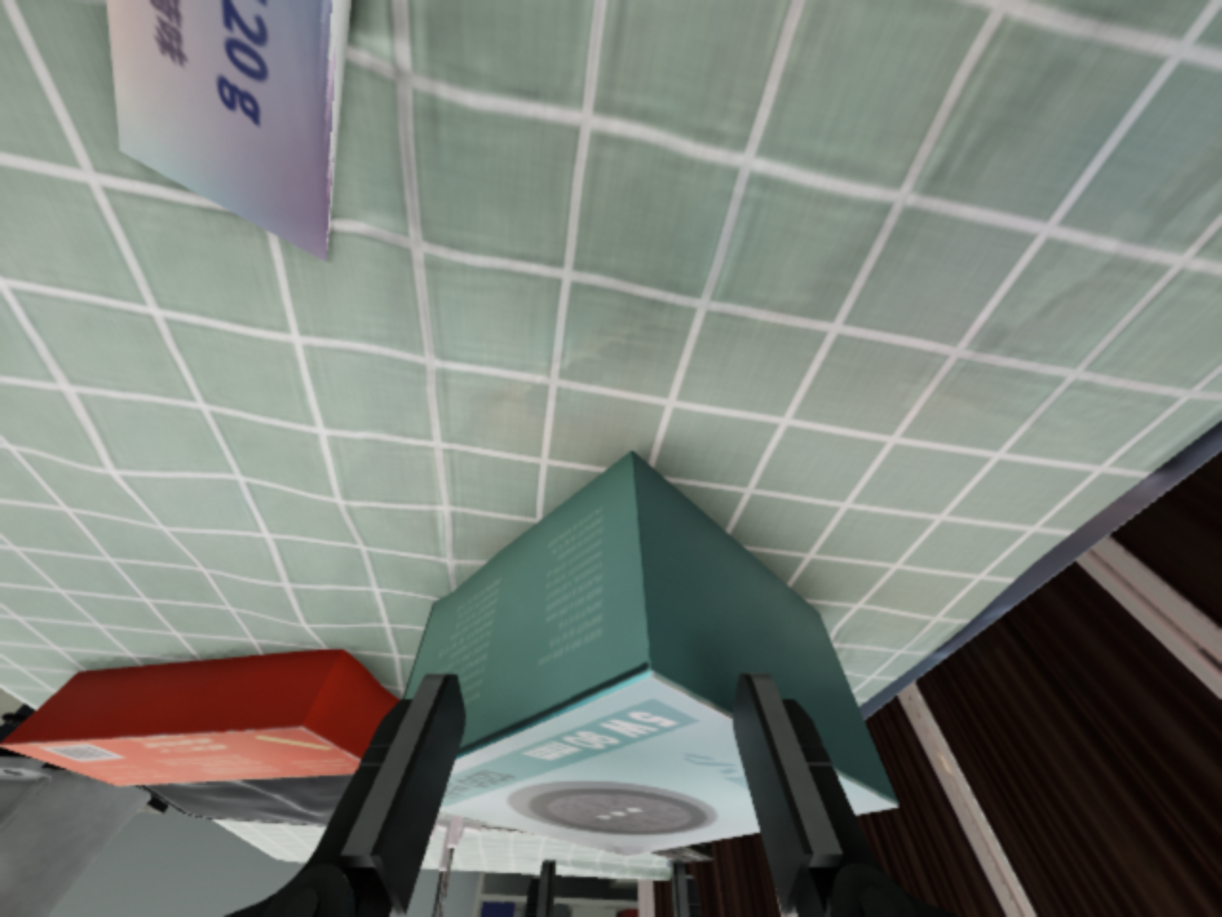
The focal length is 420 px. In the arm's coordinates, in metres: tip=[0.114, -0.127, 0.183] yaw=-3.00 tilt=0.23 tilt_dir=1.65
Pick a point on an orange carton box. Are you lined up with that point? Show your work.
Orange carton box: at (289, 728)
Going straight down, the gripper lands at: (606, 462)
Error right in the image ≈ -0.190 m
Error up in the image ≈ -0.165 m
Image right, in the arm's axes = (cos(yaw), sin(yaw)) = (cos(-3.00), sin(-3.00)) = (-0.990, -0.141)
Image up, in the arm's axes = (-sin(yaw), cos(yaw)) = (0.141, -0.990)
Move = error right · image right + error up · image up = -0.190 · (-0.990, -0.141) + (-0.165) · (0.141, -0.990) = (0.165, 0.190) m
New position = tip + move = (0.114, -0.127) + (0.165, 0.190) = (0.279, 0.063) m
Distance to move = √(0.165² + 0.190²) = 0.252 m
Lined up (within 0.02 m)? 0.252 ≥ 0.02, so no
